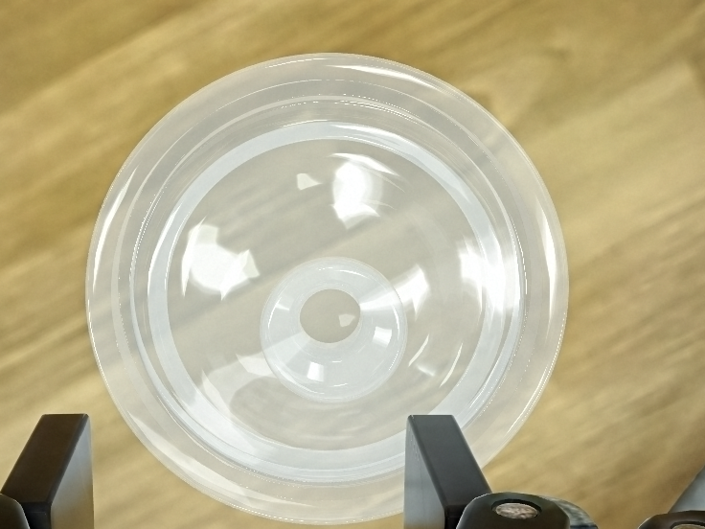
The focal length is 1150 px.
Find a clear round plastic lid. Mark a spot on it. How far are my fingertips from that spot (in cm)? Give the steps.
Where the fingertips would meet: at (249, 468), depth ≈ 17.9 cm
Clear round plastic lid: at (261, 284), depth ≈ 21.3 cm
Ahead = object depth - fingertip depth = 21.3 - 17.9 = 3.4 cm
Right of the fingertips ≈ 0.2 cm
Down from the fingertips ≈ -2.9 cm
Straight-line distance = √(ahead² + right² + down²) = √(3.4² + 0.2² + (-2.9)²) = 4.5 cm
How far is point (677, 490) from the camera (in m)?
0.243
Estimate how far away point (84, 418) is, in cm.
17.1
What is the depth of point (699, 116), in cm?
22.5
